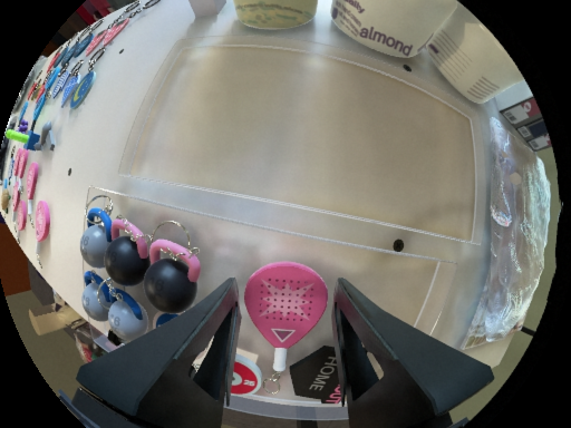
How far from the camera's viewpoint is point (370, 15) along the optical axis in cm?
7.8

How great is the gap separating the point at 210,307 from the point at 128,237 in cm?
6.9

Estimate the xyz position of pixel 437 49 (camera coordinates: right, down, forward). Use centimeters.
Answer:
(13.1, -14.2, 9.5)

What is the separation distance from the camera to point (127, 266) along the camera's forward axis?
79 millimetres

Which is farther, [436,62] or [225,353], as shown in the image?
[436,62]

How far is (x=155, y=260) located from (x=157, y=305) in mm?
24

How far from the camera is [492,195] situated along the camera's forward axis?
4.07 inches

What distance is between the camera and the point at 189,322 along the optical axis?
0.170 ft

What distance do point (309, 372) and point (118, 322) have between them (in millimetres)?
119

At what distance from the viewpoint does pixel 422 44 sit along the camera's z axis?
89mm

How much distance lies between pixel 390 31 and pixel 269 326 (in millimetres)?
203

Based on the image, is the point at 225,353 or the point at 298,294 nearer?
the point at 225,353

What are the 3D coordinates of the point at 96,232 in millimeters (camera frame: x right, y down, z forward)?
(-114, 11, 83)

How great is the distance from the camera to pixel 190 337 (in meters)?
0.045

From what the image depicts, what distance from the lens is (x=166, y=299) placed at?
0.076 m

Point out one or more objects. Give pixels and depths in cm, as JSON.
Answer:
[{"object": "pink paddle keychain", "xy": [298, 313], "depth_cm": 9.5}, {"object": "clear plastic tray", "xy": [209, 103], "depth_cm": 10.8}, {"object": "clear plastic bag", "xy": [509, 198], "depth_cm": 9.7}]

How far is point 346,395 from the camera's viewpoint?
62 mm
